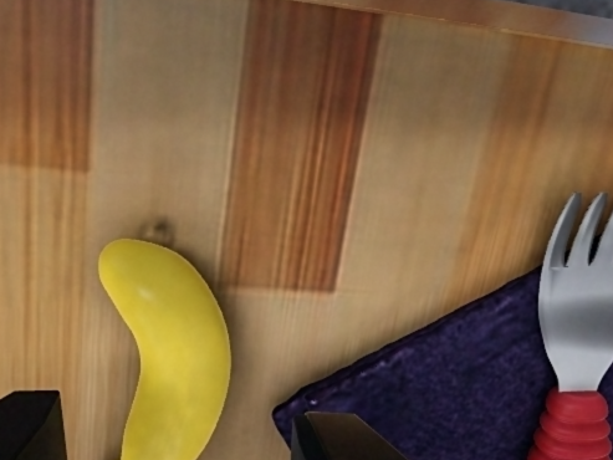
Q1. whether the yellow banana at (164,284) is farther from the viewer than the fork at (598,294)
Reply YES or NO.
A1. NO

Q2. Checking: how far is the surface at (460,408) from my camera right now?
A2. 14.0 cm.

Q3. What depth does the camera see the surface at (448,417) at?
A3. 14.0 cm.

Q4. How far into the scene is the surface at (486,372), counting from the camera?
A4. Approximately 14.0 cm.

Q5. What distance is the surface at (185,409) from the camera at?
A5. The camera is 10.2 cm from the surface at (185,409).

